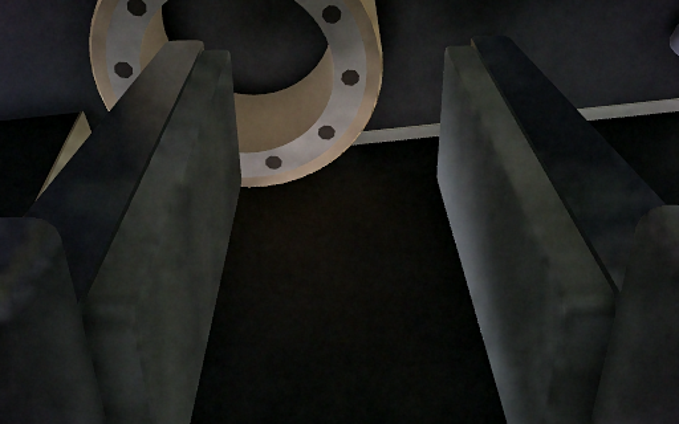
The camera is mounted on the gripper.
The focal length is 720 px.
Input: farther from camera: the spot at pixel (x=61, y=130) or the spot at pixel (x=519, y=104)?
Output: spot at pixel (x=61, y=130)
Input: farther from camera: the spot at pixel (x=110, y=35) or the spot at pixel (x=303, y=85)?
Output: spot at pixel (x=303, y=85)
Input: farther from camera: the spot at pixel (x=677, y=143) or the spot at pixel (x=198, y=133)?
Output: spot at pixel (x=677, y=143)
